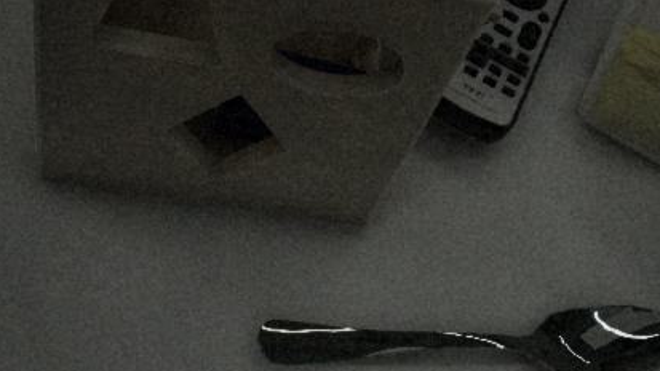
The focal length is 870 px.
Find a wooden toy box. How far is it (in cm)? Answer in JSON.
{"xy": [125, 119], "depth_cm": 31.8}
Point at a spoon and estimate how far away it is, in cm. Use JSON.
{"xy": [614, 339], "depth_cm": 37.8}
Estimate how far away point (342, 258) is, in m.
0.372
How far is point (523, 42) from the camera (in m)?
0.444
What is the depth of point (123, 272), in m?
0.341
